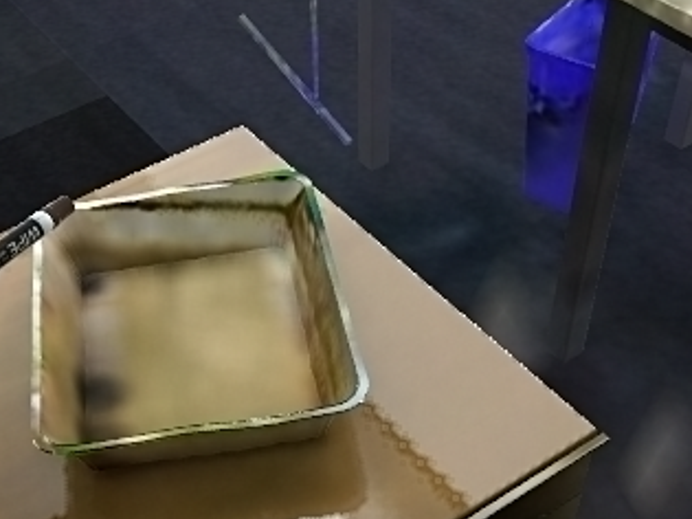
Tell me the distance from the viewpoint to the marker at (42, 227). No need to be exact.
0.80 meters.
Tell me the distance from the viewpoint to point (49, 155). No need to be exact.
2.47 meters.
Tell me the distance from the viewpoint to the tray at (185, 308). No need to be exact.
0.96 meters.
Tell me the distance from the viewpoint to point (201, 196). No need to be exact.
0.98 meters.
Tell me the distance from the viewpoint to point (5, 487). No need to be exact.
0.81 meters.
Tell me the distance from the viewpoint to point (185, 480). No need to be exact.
0.82 meters.
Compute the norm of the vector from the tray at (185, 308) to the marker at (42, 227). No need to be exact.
0.19 meters.
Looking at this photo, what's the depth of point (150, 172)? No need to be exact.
1.11 meters.
